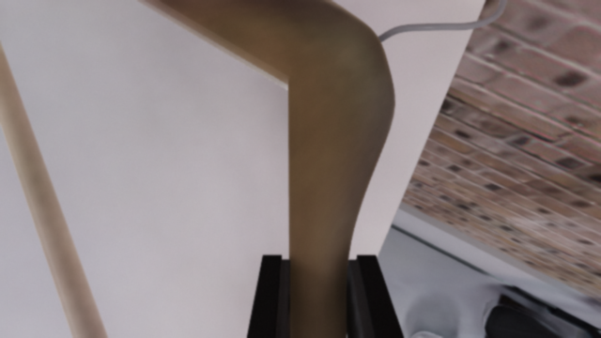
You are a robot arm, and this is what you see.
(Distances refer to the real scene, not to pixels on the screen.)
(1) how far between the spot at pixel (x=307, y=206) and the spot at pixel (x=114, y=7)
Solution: roughly 9.3 inches
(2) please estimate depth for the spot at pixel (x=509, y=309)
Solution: roughly 60.6 inches
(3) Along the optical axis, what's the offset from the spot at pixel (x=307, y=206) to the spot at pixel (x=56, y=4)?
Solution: roughly 4.6 inches
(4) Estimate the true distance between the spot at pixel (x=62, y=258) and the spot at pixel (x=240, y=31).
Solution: roughly 4.3 inches
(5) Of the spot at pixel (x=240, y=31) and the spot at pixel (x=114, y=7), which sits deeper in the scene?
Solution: the spot at pixel (x=114, y=7)
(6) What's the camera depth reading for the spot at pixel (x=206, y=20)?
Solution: roughly 4.8 inches
